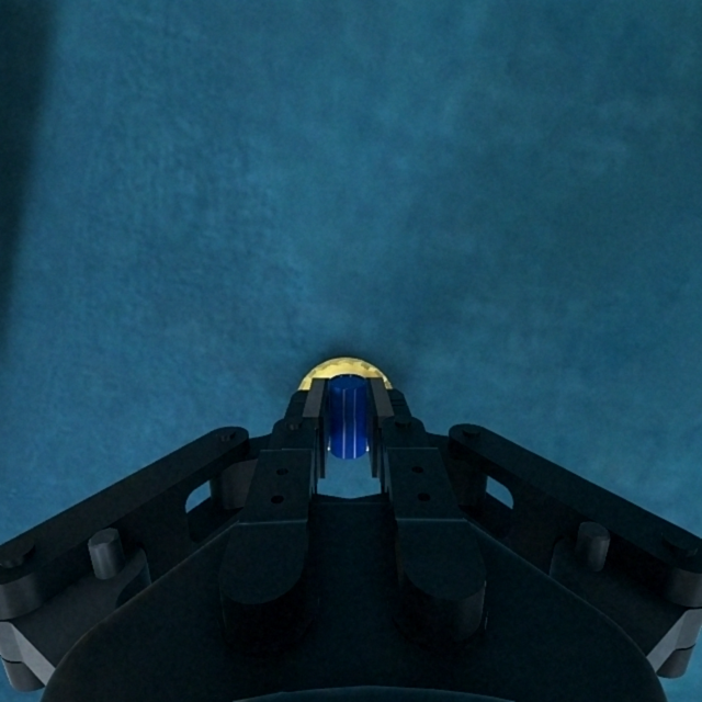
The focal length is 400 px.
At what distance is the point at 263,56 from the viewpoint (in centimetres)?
15.7

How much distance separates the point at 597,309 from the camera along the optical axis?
0.188m

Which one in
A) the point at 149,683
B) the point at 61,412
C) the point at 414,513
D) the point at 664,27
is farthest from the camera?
the point at 61,412

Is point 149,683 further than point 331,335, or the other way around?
point 331,335

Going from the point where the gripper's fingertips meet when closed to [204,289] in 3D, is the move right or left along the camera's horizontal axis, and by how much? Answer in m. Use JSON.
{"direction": "left", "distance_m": 0.067}

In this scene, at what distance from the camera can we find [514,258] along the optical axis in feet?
0.594

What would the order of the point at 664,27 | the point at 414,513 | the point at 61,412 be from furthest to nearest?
the point at 61,412 > the point at 664,27 > the point at 414,513

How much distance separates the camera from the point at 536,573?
0.067 metres

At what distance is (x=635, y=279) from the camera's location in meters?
0.184

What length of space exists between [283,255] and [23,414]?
15.7 centimetres

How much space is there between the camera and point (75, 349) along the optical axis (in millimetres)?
192

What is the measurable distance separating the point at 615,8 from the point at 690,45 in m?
0.034

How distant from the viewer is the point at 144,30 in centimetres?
15.4

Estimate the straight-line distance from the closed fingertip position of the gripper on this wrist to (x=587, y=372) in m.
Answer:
0.128

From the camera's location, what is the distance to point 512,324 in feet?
0.624

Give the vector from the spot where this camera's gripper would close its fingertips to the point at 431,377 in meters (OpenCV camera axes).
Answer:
(0.042, -0.008, 0.045)

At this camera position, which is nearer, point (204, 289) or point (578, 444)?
point (204, 289)

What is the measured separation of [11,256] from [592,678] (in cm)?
24.0

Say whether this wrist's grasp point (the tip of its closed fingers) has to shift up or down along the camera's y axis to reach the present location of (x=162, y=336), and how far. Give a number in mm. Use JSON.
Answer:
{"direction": "up", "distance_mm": 29}

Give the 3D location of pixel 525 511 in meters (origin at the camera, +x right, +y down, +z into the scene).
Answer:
(0.040, 0.037, 0.090)

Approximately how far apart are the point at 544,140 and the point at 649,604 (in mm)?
168

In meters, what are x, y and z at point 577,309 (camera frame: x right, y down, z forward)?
(0.108, -0.020, 0.188)

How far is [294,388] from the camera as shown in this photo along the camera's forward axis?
0.653 ft

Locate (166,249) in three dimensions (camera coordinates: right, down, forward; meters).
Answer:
(-0.083, -0.046, 0.179)

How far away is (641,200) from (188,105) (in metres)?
0.197

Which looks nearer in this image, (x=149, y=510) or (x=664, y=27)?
(x=149, y=510)

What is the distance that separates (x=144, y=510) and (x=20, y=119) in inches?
7.00
